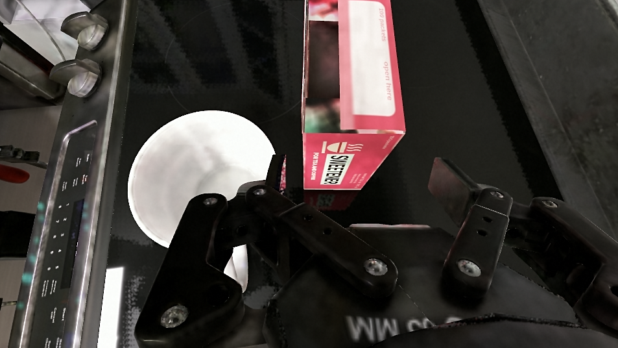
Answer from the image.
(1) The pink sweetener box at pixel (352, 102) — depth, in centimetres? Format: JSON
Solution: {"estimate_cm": 18.3}
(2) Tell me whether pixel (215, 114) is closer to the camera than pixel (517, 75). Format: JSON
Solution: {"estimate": true}
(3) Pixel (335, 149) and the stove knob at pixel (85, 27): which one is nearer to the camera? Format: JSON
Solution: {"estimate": "pixel (335, 149)"}
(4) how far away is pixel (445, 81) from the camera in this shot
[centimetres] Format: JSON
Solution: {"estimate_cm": 36.6}
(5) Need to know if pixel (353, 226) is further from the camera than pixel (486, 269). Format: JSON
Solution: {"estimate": true}
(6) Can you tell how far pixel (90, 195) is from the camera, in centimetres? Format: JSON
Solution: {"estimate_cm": 31.7}
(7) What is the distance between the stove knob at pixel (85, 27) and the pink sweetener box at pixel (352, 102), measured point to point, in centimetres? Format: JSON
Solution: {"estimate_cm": 42.1}
